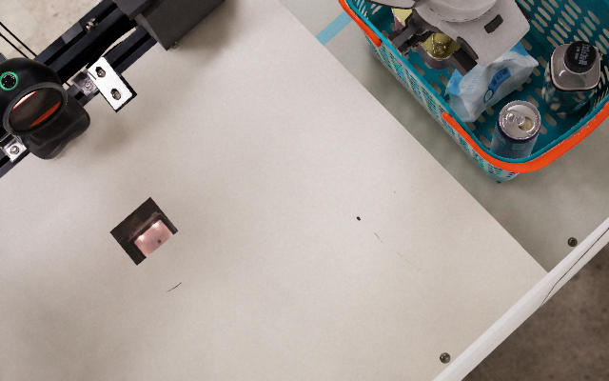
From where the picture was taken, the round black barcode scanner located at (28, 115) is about 4.2 ft away.
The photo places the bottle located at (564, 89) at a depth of 4.4 ft.
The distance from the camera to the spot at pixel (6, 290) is 4.4 ft.
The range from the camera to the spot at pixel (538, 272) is 4.2 ft.
